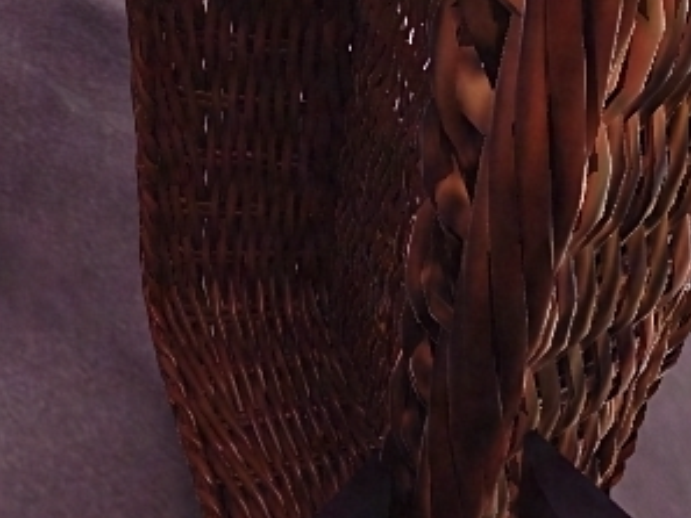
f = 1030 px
Give me the range from the camera to the spot at (375, 63). Reply in plain English.
Answer: From where the picture was taken, the spot at (375, 63) is about 25.9 centimeters away.
How far from the camera would you say the spot at (222, 263) is? Reply in plain English.
Answer: The depth at the spot at (222, 263) is 33.3 centimeters.
What depth does the camera see the spot at (364, 96) at? Reply in plain English.
Answer: The depth at the spot at (364, 96) is 26.7 centimeters.
